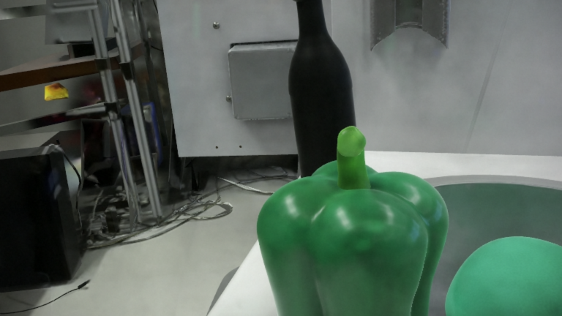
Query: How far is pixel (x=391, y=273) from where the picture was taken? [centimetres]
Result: 11.4 centimeters.
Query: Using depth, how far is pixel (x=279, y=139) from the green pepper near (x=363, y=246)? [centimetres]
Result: 50.4 centimeters.
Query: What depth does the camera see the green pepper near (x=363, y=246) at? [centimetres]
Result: 11.3 centimeters.
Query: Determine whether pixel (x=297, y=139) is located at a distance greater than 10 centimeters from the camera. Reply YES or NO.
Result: YES.
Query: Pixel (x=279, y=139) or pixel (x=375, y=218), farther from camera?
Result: Pixel (x=279, y=139).
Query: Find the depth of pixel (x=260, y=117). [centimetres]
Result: 57.8 centimeters.
